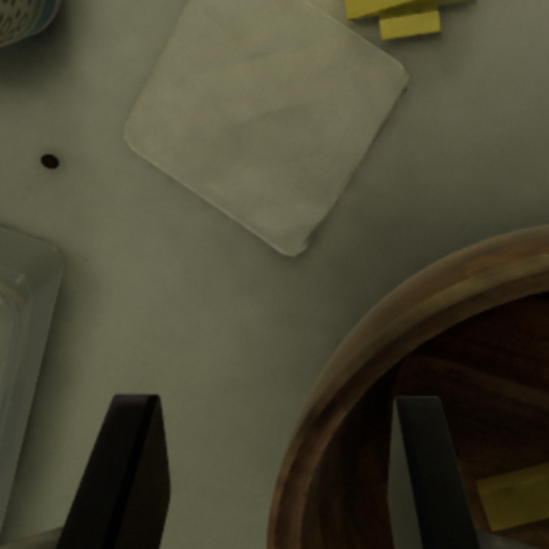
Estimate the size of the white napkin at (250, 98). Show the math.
True size ≈ 12.7 cm
Endpoints: (165, 43), (356, 167)
Apparent size = sqrt((356 - 165)^2 + (167 - 43)^2) = 228 px
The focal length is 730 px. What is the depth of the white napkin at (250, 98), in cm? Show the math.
Depth = focal length * true size / apparent size = 730 * 12.7 / 228 = 40.7 cm
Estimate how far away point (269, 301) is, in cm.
45.2
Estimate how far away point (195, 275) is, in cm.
45.1
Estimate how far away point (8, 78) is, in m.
0.423
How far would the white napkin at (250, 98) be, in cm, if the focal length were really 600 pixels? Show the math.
Depth = focal length * true size / apparent size = 600 * 12.7 / 228 = 33.4 cm
